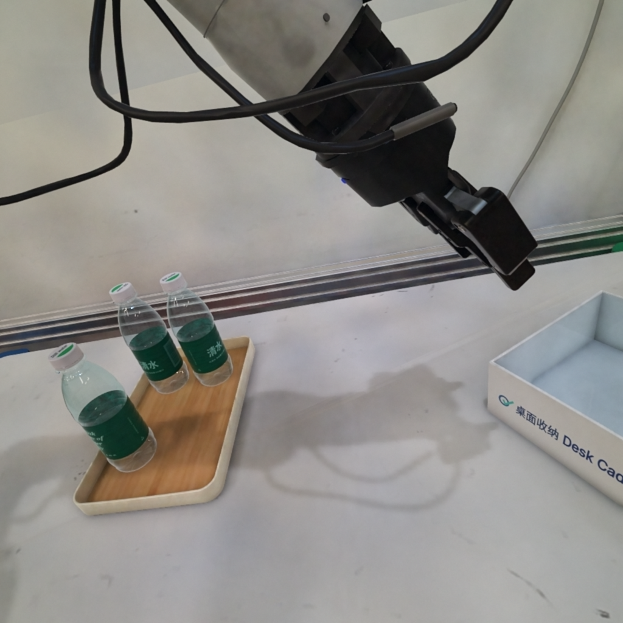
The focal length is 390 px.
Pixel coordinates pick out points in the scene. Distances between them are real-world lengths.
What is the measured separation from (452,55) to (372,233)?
0.794 metres

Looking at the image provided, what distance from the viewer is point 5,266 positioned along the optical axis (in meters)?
1.023

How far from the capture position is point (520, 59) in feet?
2.356

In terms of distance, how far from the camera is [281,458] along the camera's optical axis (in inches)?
19.29

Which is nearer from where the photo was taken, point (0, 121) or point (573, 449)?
point (573, 449)

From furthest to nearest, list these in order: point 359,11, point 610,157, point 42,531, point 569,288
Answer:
point 610,157 > point 569,288 > point 42,531 > point 359,11

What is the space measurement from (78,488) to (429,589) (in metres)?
0.422

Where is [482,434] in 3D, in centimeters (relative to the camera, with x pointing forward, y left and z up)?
(45.5, -19.8, -14.2)

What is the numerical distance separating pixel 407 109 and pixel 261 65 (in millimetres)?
83

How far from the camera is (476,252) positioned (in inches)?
10.79

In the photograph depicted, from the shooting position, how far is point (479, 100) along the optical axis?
75.8 cm

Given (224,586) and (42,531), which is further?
(42,531)

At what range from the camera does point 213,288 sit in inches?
37.85

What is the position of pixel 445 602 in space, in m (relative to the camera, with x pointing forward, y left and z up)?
(0.330, -0.113, -0.245)

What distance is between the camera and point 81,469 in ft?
1.806

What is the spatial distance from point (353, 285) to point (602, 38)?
63.0 centimetres

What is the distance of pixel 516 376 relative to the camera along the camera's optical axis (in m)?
0.410
